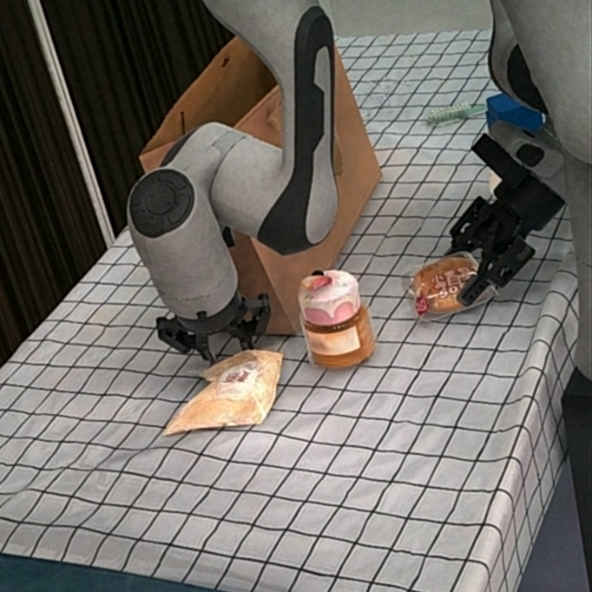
- the pink dessert aperture needed: 0.07 metres.
- farther from viewpoint the bread snack located at (431, 292) vs the light green brush: The light green brush.
- true distance the bread snack located at (431, 292) to the light green brush located at (443, 117): 0.56 metres.
